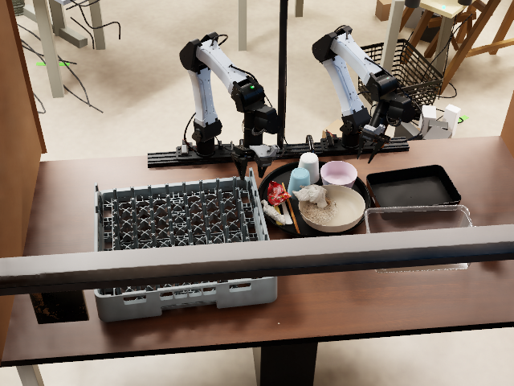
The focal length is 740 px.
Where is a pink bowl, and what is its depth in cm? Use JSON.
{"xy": [338, 170], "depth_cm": 245.9}
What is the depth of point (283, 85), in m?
2.360
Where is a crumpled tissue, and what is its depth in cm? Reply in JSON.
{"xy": [278, 218], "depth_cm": 228.4}
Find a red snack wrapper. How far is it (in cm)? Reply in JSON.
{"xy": [279, 195], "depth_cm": 234.9}
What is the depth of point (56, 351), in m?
1.938
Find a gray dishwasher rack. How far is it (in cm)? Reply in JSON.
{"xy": [193, 186], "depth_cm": 237.4}
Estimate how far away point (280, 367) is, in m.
2.503
